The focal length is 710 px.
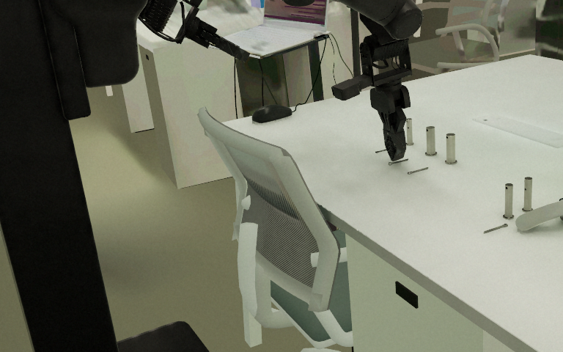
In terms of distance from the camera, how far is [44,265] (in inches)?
54.71

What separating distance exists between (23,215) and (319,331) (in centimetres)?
64.7

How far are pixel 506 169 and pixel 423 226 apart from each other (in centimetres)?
32.4

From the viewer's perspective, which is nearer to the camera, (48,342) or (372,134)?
(48,342)

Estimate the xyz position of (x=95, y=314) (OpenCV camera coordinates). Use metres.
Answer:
(-0.387, 0.289, 1.470)

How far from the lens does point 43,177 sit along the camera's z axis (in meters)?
1.341

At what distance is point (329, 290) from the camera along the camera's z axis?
1.432m

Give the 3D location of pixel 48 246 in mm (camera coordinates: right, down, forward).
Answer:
(-456, 139, 1383)

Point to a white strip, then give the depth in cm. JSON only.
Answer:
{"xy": [551, 138], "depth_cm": 161.8}

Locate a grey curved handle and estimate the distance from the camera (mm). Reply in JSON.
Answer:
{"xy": [536, 219], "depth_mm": 1195}

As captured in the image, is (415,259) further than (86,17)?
No

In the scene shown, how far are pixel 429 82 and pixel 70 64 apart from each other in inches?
49.75

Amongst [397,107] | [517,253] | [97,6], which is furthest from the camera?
[397,107]

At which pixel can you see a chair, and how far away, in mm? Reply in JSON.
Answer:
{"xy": [300, 243], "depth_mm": 1511}

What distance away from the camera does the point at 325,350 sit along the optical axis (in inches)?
77.10

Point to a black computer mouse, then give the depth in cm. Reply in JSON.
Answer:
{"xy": [279, 110], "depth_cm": 198.7}

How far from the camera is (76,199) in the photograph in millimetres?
1382

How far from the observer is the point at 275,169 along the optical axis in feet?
4.547

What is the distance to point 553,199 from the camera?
132.4 centimetres

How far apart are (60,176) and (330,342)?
2.198 ft

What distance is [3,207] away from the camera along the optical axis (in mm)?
1322
